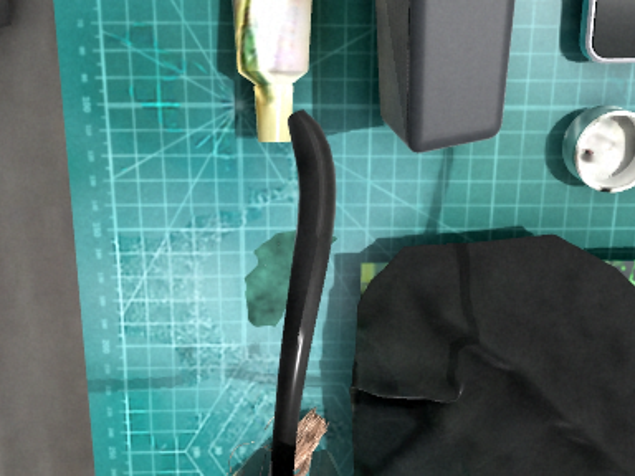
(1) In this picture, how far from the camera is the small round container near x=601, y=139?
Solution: About 13.0 in
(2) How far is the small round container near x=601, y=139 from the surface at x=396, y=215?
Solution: About 3.3 in
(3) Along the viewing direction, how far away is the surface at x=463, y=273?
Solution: About 12.6 in
